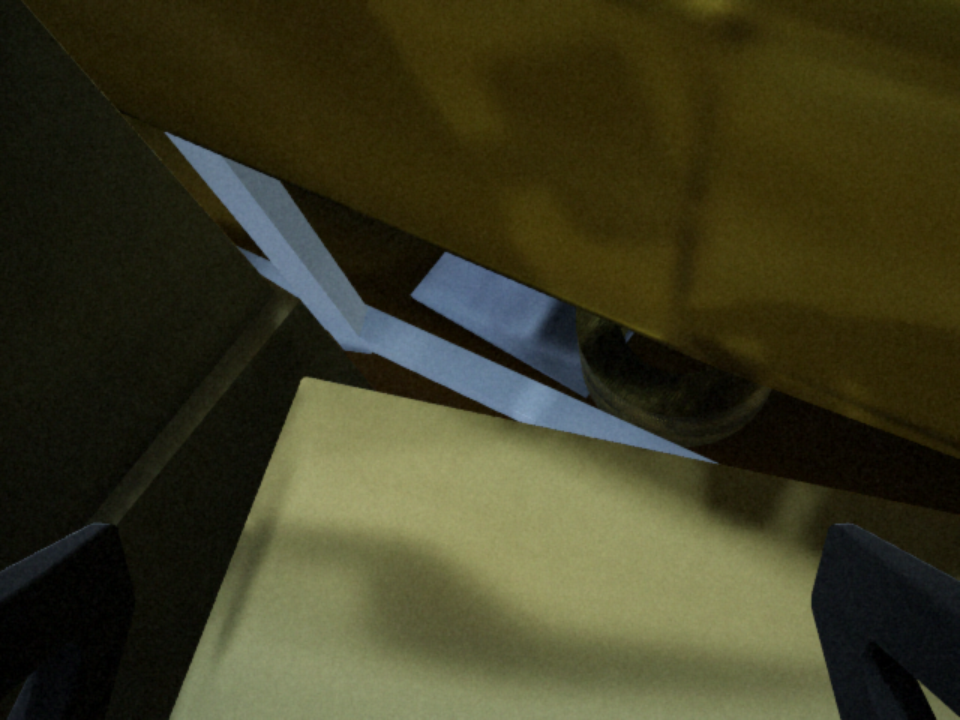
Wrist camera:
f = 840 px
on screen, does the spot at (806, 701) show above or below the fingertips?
The spot at (806, 701) appears below the fingertips in the photo.
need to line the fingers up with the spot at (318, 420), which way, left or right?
Going by the photo, left.
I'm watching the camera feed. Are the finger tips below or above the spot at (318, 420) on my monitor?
The finger tips appear below the spot at (318, 420) in the picture.
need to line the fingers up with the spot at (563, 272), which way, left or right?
Going by the photo, right.
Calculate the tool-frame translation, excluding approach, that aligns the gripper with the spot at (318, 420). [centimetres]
Move 5.5cm left and 8.4cm down.
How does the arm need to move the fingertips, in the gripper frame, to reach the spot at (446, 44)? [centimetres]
0.7cm left, 4.4cm up and 13.2cm forward.
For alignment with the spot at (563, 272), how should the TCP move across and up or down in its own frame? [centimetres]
Move 2.9cm right and 3.5cm down.
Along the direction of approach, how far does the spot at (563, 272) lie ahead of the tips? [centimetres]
Approximately 17.8cm.
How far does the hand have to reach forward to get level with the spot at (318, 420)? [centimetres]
16.3cm.
